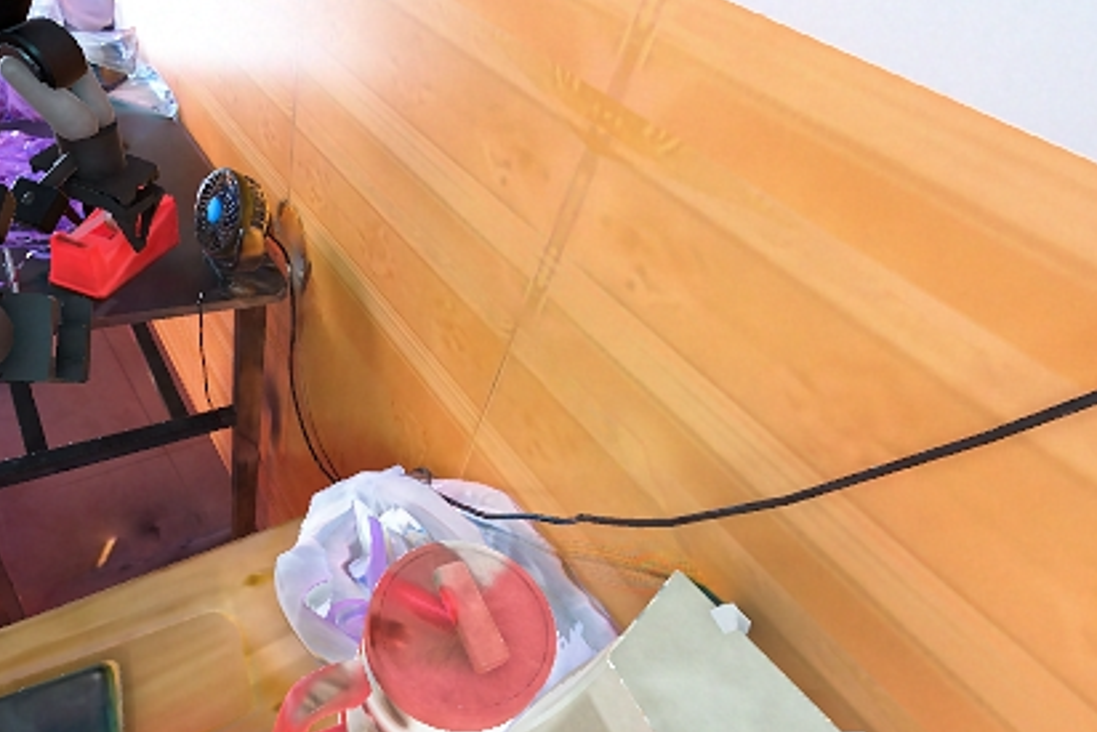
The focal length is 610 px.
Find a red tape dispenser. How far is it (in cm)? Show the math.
Position in the image: (110, 259)
Edge pixels: (48, 278), (178, 234)
Span in pixels = sqrt((178 - 48)^2 + (278 - 234)^2) = 137 px
Physical span: about 15.4 cm
Distance = focal length * physical span / span in pixels = 610 * 15.4 / 137 = 68.6 cm
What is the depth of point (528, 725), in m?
0.409
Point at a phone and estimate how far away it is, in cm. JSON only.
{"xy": [75, 725], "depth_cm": 41.9}
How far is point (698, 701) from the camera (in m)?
0.417
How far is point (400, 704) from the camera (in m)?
0.293
